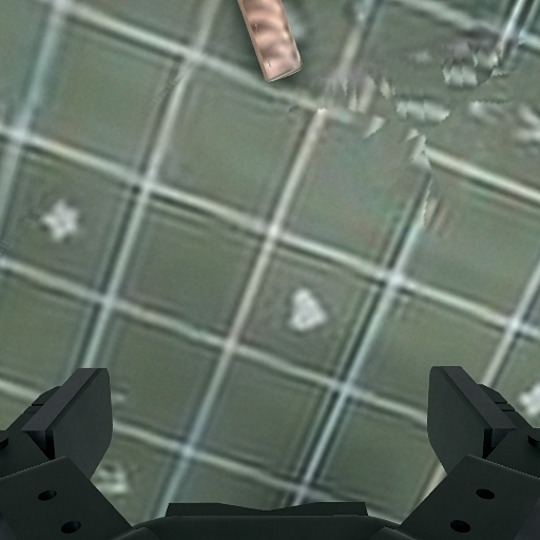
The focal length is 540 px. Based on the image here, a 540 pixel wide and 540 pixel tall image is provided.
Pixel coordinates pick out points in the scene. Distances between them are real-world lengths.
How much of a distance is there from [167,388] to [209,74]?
4.76 inches

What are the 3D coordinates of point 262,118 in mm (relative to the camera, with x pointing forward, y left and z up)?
(198, 3, 55)

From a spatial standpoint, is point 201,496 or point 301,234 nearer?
point 301,234

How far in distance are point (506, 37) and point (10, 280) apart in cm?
20.3

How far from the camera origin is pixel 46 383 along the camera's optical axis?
0.713 ft

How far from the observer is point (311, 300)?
21.0 cm

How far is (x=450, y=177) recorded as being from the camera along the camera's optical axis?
20.1cm

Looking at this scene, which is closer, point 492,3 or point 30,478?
point 30,478

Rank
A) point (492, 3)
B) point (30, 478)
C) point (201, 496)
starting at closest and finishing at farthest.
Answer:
point (30, 478) < point (492, 3) < point (201, 496)

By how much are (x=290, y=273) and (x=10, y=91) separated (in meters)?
0.122

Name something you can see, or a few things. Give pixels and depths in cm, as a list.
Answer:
- beige stick (271, 44): 17.9 cm

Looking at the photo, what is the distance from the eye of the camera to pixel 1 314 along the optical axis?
8.34 inches

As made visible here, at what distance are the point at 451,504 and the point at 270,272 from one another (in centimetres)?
14.0

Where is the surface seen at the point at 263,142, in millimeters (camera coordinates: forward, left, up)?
(199, 3, 46)

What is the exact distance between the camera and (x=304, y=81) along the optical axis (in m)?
0.195

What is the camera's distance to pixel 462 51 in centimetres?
19.3

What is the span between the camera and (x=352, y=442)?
0.221m

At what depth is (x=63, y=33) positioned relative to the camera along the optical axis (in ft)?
0.631
